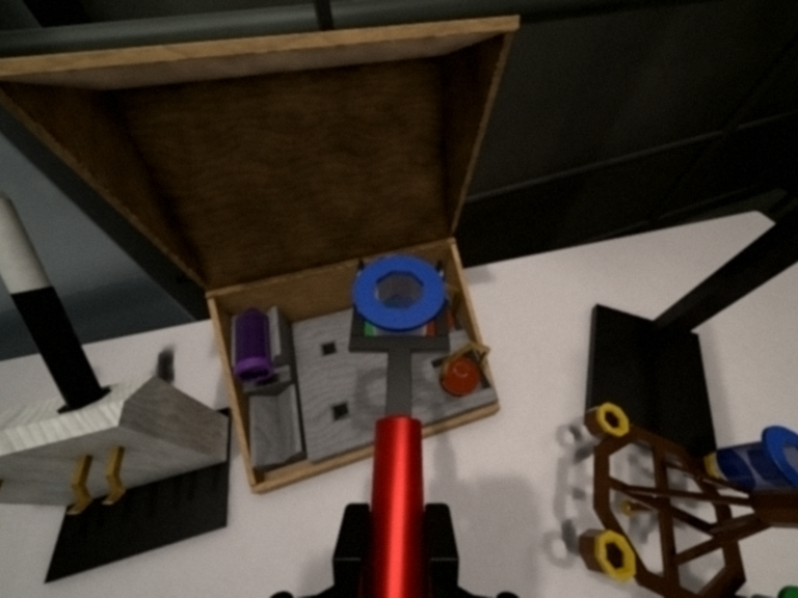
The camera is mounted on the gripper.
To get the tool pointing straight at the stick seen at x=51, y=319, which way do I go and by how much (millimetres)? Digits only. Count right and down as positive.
(-196, -42)
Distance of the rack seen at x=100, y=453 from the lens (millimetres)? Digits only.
193
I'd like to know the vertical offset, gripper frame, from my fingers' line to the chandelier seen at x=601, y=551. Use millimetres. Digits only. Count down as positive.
+100
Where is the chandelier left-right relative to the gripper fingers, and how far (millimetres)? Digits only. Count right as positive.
+122
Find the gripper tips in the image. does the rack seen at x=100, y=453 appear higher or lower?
higher
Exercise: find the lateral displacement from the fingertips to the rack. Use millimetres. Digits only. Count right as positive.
-189
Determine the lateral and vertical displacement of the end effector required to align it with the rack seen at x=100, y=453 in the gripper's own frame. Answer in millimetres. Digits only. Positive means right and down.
(-189, +45)
